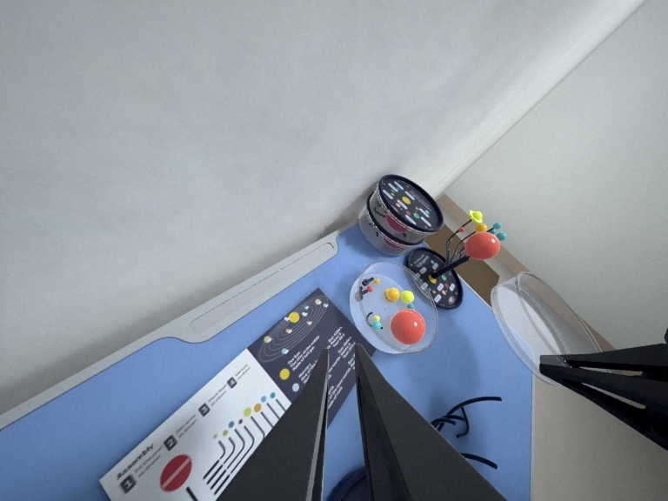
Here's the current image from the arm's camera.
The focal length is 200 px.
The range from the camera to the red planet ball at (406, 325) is 23.9 cm.
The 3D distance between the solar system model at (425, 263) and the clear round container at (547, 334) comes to 17.9 cm.
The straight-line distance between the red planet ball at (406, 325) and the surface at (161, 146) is 26.2 cm.
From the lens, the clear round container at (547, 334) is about 26.0 cm away.
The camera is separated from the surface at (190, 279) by 19.3 cm.
